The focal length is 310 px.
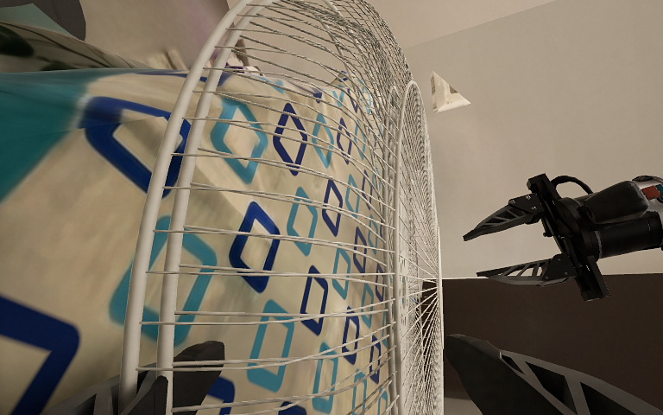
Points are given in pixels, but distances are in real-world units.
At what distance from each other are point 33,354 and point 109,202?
5.5 centimetres

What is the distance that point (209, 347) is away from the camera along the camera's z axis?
10.1 centimetres

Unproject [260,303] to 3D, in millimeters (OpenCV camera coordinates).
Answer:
(-46, 62, 205)

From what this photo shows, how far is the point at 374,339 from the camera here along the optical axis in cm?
40.8

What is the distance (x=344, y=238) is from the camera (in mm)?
357

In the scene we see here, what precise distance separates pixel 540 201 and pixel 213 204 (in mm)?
371

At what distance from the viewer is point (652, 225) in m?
0.310

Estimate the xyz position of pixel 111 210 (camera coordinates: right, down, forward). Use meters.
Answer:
(-0.088, 0.001, 0.127)

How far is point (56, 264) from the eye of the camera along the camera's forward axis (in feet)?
0.354

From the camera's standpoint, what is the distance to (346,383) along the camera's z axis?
313 millimetres

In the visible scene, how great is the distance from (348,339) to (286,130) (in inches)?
8.67

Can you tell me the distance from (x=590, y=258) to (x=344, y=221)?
25.8 centimetres

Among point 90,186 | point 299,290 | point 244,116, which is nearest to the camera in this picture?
point 90,186

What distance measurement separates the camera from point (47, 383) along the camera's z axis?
102mm

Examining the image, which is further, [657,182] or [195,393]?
[657,182]

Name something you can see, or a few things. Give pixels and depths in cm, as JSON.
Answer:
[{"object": "white wire fan grilles", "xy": [401, 189], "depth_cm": 30.4}]

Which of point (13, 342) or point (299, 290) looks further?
point (299, 290)

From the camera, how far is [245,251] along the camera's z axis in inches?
7.80
